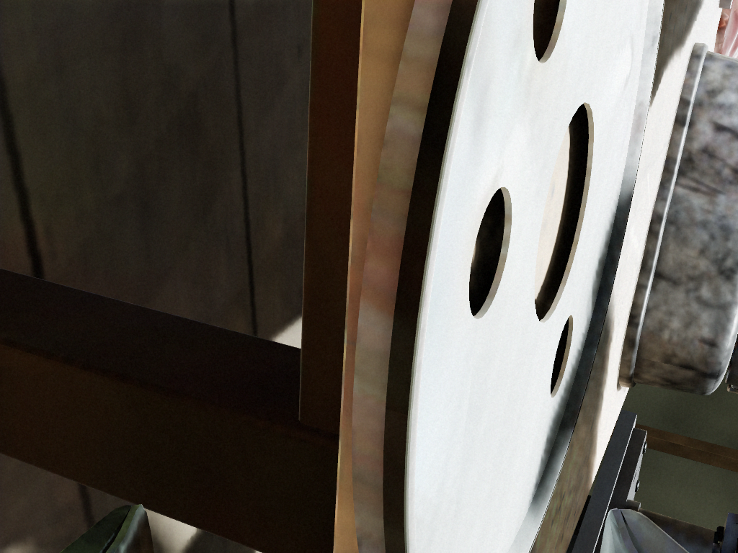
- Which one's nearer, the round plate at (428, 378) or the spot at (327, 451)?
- The round plate at (428, 378).
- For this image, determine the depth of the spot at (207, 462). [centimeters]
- Approx. 26.7 centimeters.
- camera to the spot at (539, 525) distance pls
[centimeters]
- Approx. 22.2 centimeters.
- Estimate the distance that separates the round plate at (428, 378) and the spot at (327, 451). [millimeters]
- Approx. 136 millimeters.
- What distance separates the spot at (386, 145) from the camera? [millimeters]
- Approx. 96 millimeters.
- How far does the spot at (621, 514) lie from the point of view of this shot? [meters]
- Approx. 0.095 meters.
